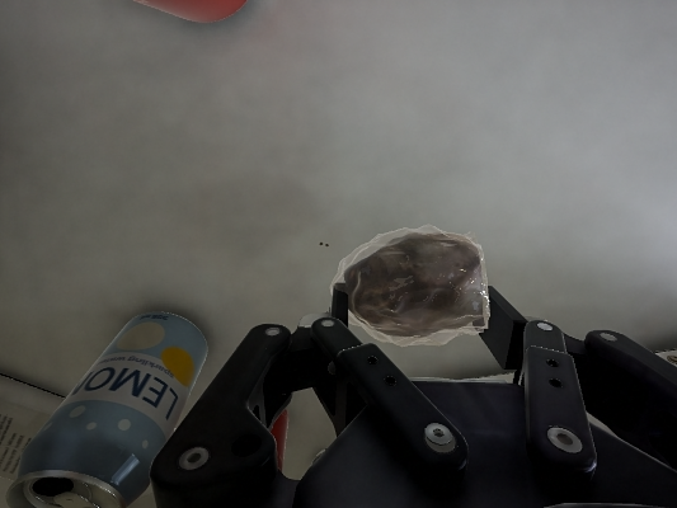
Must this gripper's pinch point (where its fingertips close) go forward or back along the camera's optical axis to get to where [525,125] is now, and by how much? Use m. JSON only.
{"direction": "forward", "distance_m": 0.040}

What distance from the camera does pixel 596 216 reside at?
0.785 ft

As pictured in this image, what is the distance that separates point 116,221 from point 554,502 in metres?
0.268

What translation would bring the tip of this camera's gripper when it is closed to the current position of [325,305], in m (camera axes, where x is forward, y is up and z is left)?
(0.103, -0.020, 0.045)

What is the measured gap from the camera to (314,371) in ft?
0.382

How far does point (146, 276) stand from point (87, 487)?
13.1 centimetres

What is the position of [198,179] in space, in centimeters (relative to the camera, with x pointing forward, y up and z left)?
(22.4, 4.8, 9.0)

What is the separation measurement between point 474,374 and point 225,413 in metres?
0.288

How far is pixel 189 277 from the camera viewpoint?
0.259 m

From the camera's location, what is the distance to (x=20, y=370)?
0.982 ft

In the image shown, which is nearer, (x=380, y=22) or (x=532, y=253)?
(x=380, y=22)

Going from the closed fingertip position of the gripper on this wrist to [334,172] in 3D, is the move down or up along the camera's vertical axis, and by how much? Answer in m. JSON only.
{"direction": "up", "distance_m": 0.075}

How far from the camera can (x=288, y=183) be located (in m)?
0.226

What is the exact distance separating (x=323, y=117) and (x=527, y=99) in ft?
0.411

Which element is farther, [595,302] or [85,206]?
[595,302]

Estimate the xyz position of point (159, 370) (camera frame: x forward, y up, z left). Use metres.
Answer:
(0.224, -0.075, 0.115)

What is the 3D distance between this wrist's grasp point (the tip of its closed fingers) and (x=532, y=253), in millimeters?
141

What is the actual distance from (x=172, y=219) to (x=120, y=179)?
3.8 cm

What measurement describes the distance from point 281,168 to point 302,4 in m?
0.089

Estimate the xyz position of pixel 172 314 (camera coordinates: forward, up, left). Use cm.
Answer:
(26.4, -4.6, 12.7)

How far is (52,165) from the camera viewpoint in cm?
21.9

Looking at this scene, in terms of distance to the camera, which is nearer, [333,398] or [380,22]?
[333,398]

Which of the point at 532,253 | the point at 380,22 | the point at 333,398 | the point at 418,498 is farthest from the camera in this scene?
the point at 532,253

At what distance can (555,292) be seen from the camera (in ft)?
0.886

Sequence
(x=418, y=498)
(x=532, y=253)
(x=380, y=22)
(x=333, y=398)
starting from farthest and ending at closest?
(x=532, y=253), (x=380, y=22), (x=333, y=398), (x=418, y=498)

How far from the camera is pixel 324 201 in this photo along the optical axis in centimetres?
23.2

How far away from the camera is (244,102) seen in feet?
0.665
